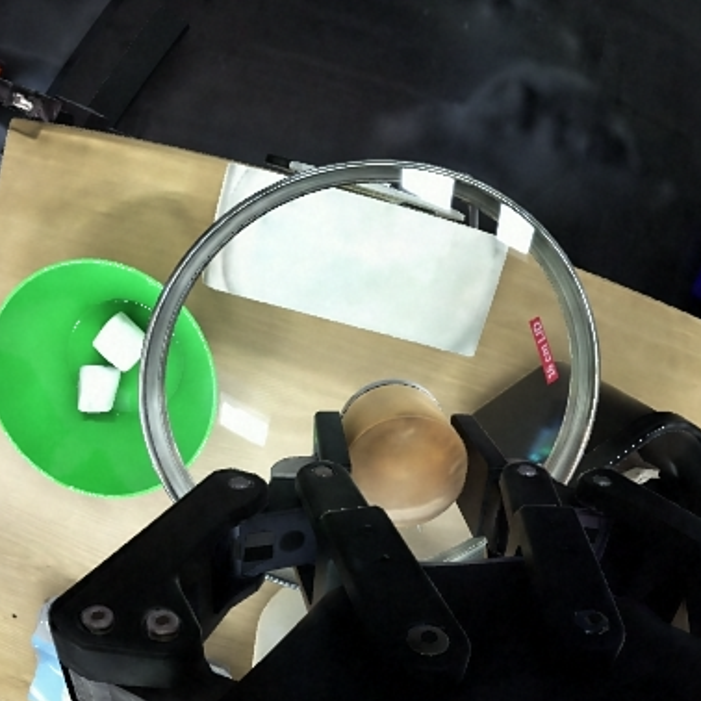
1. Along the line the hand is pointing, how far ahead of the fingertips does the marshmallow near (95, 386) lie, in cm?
Around 19.6cm.
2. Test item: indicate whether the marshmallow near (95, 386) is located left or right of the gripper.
Left.
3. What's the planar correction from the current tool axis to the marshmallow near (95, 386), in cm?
16.8cm left and 5.5cm down.
